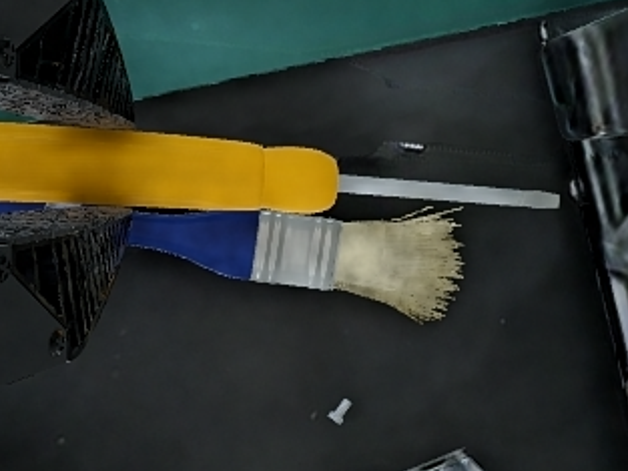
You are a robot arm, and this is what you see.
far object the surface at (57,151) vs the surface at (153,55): the surface at (153,55)
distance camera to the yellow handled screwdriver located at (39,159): 0.189 metres
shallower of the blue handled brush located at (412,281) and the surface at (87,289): the surface at (87,289)
